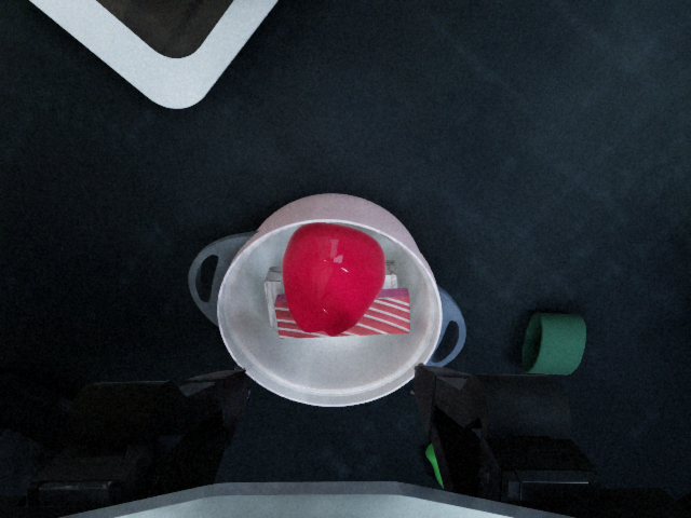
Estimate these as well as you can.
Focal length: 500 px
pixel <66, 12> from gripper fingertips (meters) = 0.19
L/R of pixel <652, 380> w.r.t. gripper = right
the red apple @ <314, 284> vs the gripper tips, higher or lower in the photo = higher
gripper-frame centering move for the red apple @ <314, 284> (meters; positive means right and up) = [-0.01, 0.03]
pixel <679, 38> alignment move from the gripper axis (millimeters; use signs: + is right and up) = [169, 150]
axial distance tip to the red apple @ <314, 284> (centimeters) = 4
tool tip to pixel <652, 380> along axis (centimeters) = 15
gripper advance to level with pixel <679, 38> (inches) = 3
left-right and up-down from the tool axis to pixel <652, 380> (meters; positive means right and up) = [0.22, -0.05]
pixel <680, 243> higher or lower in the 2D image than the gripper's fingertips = higher
